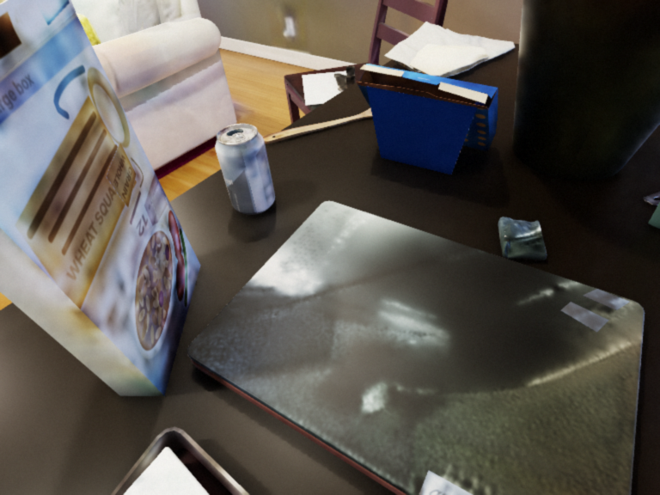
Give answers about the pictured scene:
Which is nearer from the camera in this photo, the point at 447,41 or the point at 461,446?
the point at 461,446

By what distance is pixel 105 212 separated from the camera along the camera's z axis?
12.30 inches

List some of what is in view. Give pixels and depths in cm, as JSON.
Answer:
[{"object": "white towel", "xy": [413, 54], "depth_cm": 93.9}, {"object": "black laptop", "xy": [503, 357], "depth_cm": 36.4}, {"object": "small crumpled packet", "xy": [512, 235], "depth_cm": 49.0}, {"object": "blue box", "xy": [410, 113], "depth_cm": 57.1}]

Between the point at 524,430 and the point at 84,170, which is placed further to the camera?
the point at 524,430

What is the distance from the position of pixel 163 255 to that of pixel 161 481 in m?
0.215

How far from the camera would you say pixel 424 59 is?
2.889 ft

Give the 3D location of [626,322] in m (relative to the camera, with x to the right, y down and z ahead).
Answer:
(0.294, 0.074, 0.382)

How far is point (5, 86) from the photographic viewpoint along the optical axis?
224 millimetres

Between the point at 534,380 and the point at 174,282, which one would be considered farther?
the point at 174,282

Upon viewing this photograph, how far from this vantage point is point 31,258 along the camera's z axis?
230 mm

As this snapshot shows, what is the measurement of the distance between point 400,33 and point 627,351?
1566 millimetres

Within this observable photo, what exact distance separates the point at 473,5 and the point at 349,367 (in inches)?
92.61

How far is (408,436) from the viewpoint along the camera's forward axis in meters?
0.320

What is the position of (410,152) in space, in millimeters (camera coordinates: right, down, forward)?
(130, -154, 625)

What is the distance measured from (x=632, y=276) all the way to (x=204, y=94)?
2048 mm

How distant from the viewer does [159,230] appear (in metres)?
0.404

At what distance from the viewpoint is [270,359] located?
14.86 inches

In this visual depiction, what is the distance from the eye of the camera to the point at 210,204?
23.71 inches
